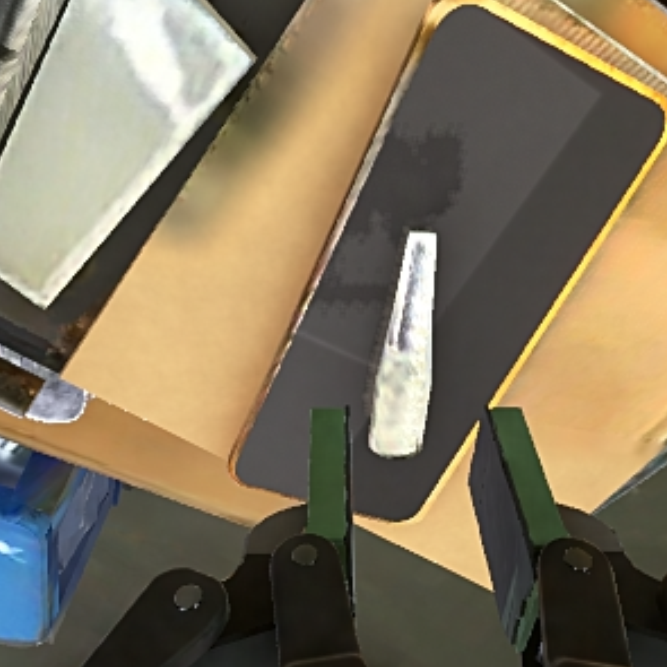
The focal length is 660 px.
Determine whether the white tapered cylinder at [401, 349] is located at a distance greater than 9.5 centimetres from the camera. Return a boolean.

true

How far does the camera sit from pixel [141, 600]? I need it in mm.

104 millimetres

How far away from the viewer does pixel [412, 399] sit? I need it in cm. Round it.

21 centimetres

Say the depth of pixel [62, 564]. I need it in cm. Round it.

92 centimetres

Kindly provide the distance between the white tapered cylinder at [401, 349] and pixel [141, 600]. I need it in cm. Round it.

12 centimetres

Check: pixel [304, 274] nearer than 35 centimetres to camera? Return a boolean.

true

